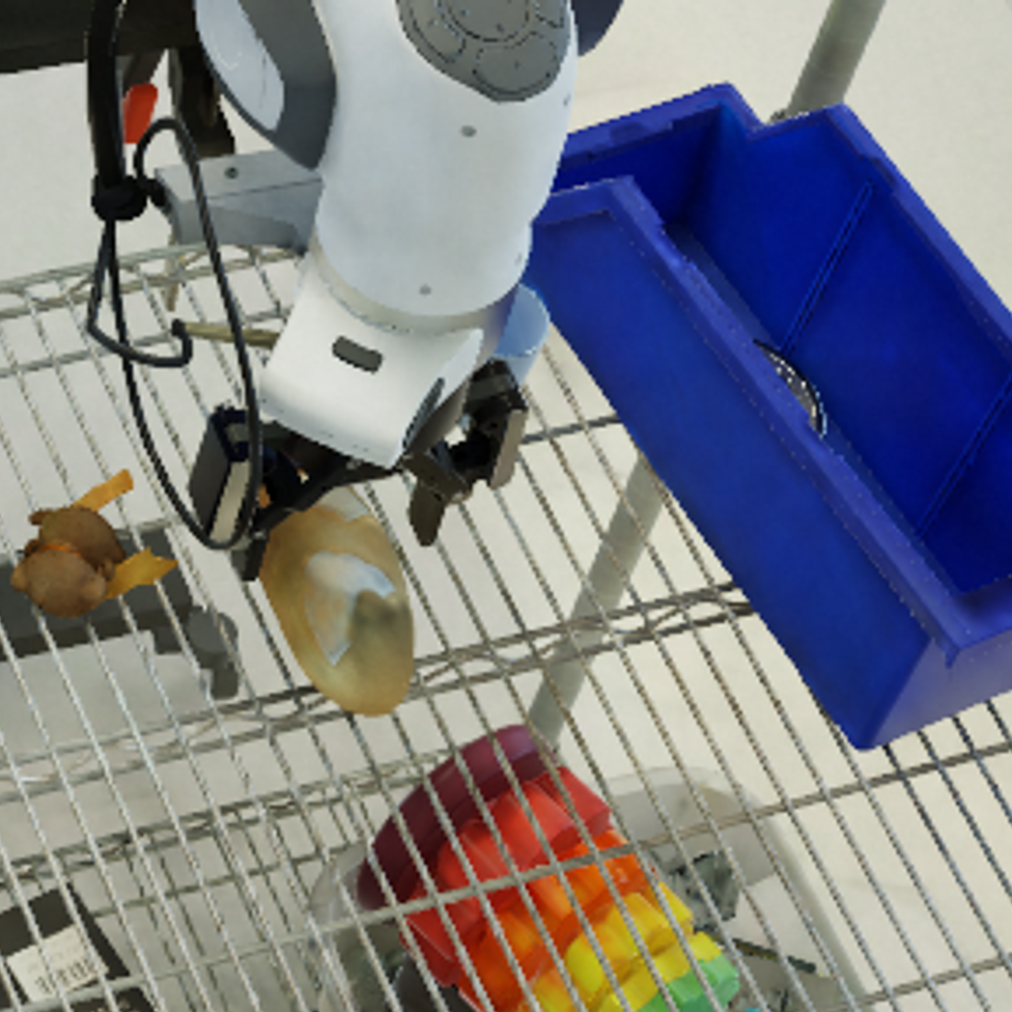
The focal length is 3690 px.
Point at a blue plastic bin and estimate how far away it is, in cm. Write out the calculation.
Location: (695, 194)
Endpoints: (674, 497), (979, 276)
Size in the image = sqrt((979 - 674)^2 + (497 - 276)^2) = 377 px
Actual size ≈ 17.4 cm
Distance = focal length * actual size / size in the image = 3690 * 17.4 / 377 = 170.3 cm
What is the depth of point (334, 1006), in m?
2.150
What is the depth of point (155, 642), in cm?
250.1
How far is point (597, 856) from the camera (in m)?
1.667
